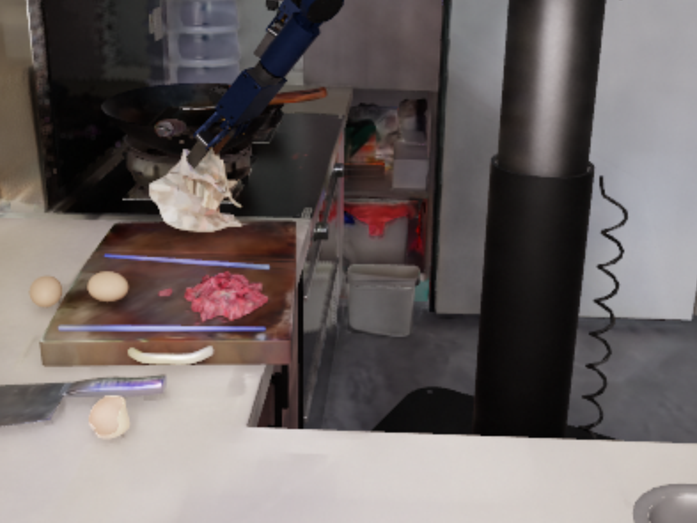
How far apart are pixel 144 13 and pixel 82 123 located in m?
0.506

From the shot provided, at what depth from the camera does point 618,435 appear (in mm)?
2389

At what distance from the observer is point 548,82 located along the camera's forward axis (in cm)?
120.8

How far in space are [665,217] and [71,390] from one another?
7.452 ft

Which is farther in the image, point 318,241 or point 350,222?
point 350,222

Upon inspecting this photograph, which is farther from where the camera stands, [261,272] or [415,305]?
[415,305]

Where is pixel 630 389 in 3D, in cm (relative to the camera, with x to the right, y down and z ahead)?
(84.6, 38.2, 261.0)

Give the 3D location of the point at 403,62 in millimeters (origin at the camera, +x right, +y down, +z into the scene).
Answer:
(178, -641, 2777)

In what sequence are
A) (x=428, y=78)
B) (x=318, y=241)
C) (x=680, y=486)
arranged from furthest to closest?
(x=428, y=78) > (x=318, y=241) > (x=680, y=486)

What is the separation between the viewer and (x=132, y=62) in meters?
2.095

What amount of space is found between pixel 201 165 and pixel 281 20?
18.49 inches

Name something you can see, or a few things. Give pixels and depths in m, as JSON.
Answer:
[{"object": "cracked empty eggshell", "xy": [110, 426], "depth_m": 1.007}, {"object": "translucent plastic drawer", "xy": [222, 16], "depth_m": 2.573}, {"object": "dark wooden cutting board", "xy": [180, 344], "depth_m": 1.130}, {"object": "white cotton rag", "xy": [183, 197], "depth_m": 1.399}]

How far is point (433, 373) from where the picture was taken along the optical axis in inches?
105.92

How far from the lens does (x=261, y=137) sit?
2.289 metres

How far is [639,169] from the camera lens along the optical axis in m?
2.776

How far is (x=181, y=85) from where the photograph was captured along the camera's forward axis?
1941 mm

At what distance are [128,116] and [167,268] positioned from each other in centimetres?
61.5

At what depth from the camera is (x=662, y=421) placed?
2.453 metres
